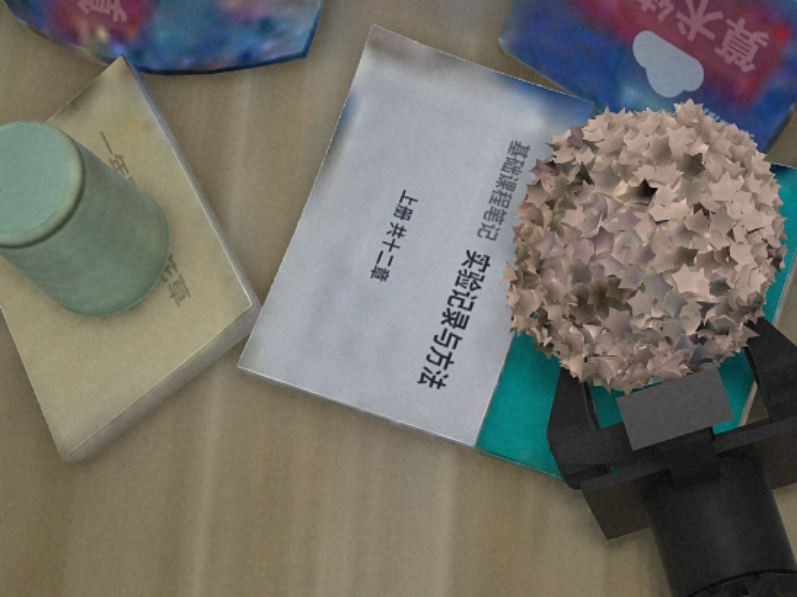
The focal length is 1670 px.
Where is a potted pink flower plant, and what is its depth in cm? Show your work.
Location: (638, 252)
Edge pixels: (596, 385), (697, 104)
Span in pixels = √((697 − 596)² + (385 − 104)²) = 299 px
Real span ≈ 13.1 cm
Distance = focal length × real span ÷ span in pixels = 1670 × 13.1 ÷ 299 = 73.2 cm
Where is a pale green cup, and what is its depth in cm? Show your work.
Location: (79, 216)
Edge pixels: (26, 275), (107, 166)
Span in pixels = √((107 − 26)² + (275 − 166)²) = 136 px
Real span ≈ 7.1 cm
Distance = focal length × real span ÷ span in pixels = 1670 × 7.1 ÷ 136 = 87.2 cm
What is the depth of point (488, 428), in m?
0.871
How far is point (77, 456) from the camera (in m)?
0.919
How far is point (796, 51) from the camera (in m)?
0.888
